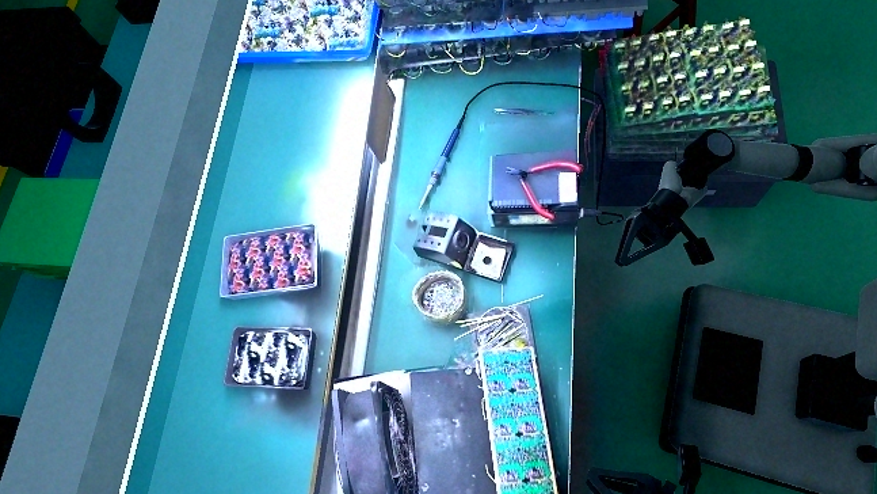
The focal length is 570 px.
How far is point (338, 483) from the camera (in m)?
0.973
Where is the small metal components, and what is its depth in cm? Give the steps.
Location: (275, 361)
Endpoints: (271, 332), (271, 385)
Span in pixels = 385 - 332 = 53 px
Physical span ~ 9.4 cm
Distance from the camera = focal length * physical span / span in pixels = 570 * 9.4 / 53 = 101.1 cm
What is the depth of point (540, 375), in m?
1.060
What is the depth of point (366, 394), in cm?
89.2
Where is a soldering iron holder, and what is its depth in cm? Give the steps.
Location: (452, 249)
Endpoints: (420, 229), (509, 259)
Span in pixels = sqrt((509 - 420)**2 + (259 - 229)**2) = 94 px
Physical span ~ 18.9 cm
Distance from the camera = focal length * physical span / span in pixels = 570 * 18.9 / 94 = 114.6 cm
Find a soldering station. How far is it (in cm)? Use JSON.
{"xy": [507, 193], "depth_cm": 109.9}
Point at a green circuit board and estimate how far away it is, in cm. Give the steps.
Location: (526, 452)
Endpoints: (490, 443), (547, 434)
Span in pixels = sqrt((547 - 490)**2 + (443 - 434)**2) = 58 px
Physical span ~ 10.1 cm
Distance from the camera = focal length * physical span / span in pixels = 570 * 10.1 / 58 = 99.3 cm
